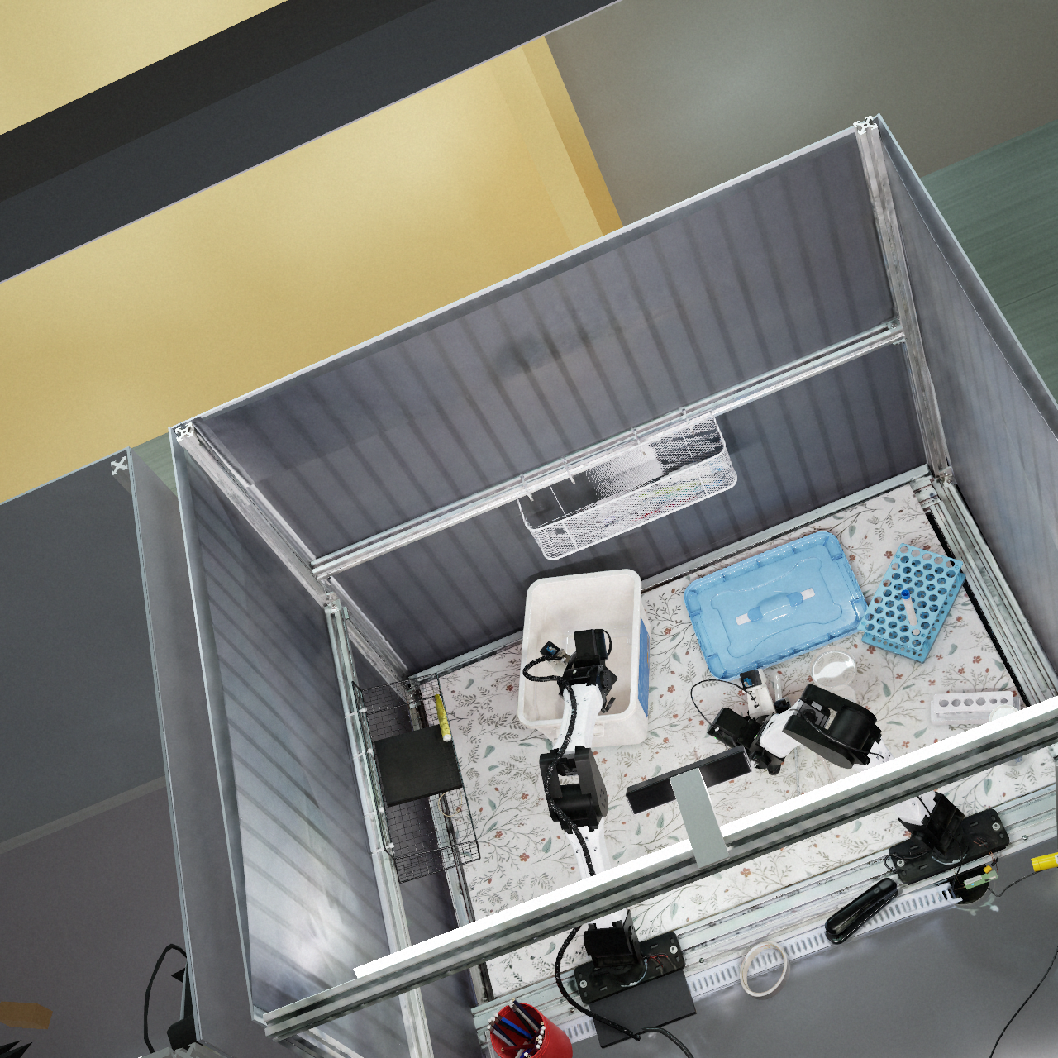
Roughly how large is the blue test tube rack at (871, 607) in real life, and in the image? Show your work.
Real size ≈ 21.1 cm
Opposite edges: (887, 651), (936, 553)
Apparent size = √((936 - 887)² + (651 - 553)²) = 110 px
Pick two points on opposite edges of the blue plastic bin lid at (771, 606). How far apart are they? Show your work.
Real size ≈ 33.6 cm
Opposite edges: (696, 636), (854, 575)
Apparent size = √((854 - 696)² + (636 - 575)²) = 169 px
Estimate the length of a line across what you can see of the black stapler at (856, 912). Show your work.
Real size ≈ 15.5 cm
Opposite edges: (826, 938), (894, 881)
Apparent size = √((894 - 826)² + (938 - 881)²) = 89 px
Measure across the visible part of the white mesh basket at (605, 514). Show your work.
Real size ≈ 14.4 cm
Opposite edges: (613, 455), (642, 524)
Apparent size = √((642 - 613)² + (524 - 455)²) = 75 px
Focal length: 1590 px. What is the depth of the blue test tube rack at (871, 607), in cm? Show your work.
Depth = focal length · real size / apparent size = 1590 · 21.1 / 110 = 305.0 cm
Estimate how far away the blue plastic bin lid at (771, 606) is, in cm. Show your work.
Depth = focal length · real size / apparent size = 1590 · 33.6 / 169 = 316.1 cm
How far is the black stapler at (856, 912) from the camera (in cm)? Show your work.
Depth = focal length · real size / apparent size = 1590 · 15.5 / 89 = 276.9 cm
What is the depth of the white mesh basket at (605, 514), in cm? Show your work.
Depth = focal length · real size / apparent size = 1590 · 14.4 / 75 = 305.3 cm
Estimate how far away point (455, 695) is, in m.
3.324
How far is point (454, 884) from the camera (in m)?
3.146
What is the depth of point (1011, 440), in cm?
241.9
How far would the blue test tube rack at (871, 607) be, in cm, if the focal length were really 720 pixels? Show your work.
Depth = focal length · real size / apparent size = 720 · 21.1 / 110 = 138.1 cm
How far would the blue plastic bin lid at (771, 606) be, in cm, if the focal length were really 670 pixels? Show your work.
Depth = focal length · real size / apparent size = 670 · 33.6 / 169 = 133.2 cm
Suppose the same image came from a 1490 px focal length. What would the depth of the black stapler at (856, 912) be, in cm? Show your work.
Depth = focal length · real size / apparent size = 1490 · 15.5 / 89 = 259.5 cm
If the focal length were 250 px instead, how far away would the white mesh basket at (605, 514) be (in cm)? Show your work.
Depth = focal length · real size / apparent size = 250 · 14.4 / 75 = 48.0 cm
